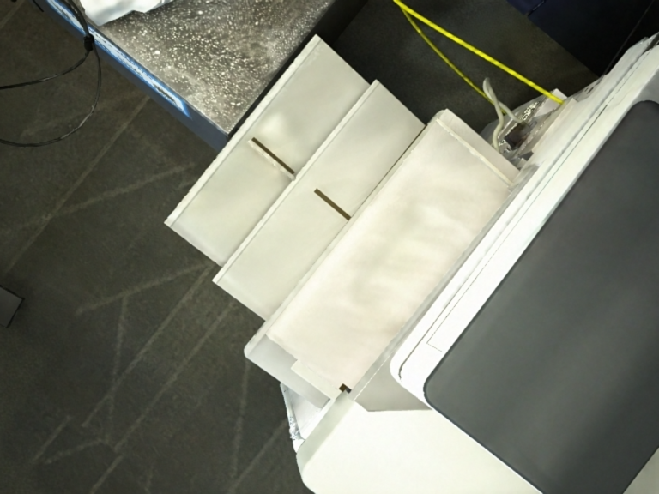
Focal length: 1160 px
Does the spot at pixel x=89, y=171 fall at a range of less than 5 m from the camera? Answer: Yes.
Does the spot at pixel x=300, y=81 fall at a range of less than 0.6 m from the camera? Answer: No.
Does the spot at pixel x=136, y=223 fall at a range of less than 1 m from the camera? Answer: No.
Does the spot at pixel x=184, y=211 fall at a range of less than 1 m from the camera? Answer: No.
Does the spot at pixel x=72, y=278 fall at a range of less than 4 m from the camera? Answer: Yes.
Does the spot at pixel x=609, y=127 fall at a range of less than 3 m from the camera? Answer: Yes.
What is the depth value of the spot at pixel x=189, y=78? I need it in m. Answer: The depth is 1.46 m.
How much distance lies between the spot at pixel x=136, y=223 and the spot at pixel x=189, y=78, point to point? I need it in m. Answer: Roughly 0.89 m.
